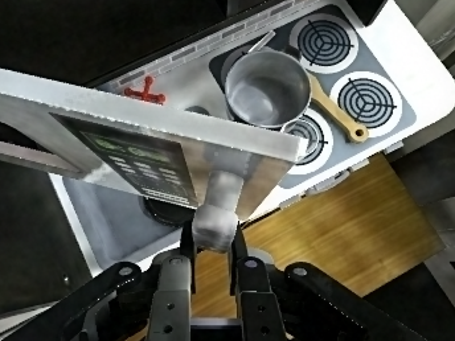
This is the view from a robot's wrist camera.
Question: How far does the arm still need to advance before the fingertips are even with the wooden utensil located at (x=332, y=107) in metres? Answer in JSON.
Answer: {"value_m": 0.345}

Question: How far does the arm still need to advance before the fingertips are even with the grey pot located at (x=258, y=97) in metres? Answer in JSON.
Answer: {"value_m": 0.365}

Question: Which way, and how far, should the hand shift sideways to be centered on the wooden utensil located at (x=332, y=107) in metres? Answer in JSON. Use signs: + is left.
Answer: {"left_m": -0.193}

